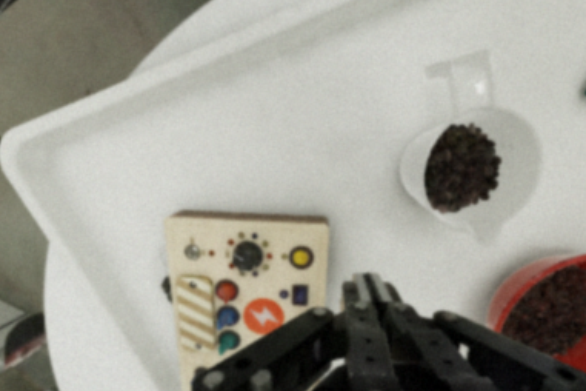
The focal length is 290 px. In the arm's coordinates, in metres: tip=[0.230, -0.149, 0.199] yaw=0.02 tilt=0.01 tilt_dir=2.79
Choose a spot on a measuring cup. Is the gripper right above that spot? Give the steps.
Measuring cup: pixel (514, 179)
Where the gripper would land: (346, 230)
Gap right in the picture ~ 0.118 m
Gap up in the picture ~ 0.062 m
Picture right, in the arm's axes = (cos(yaw), sin(yaw)) = (cos(0.02), sin(0.02)) = (1.000, 0.020)
Picture up, in the arm's axes = (-sin(yaw), cos(yaw)) = (-0.020, 1.000)
Move = gap right * picture right + gap up * picture up = 0.118 * (1.000, 0.020) + 0.062 * (-0.020, 1.000) = (0.117, 0.064) m
Target = tip + move = (0.230, -0.149) + (0.117, 0.064) = (0.347, -0.085) m
Distance to move = sqrt(0.117**2 + 0.064**2) = 0.133 m
Lined up (within 0.02 m)? 0.133 >= 0.02, so no
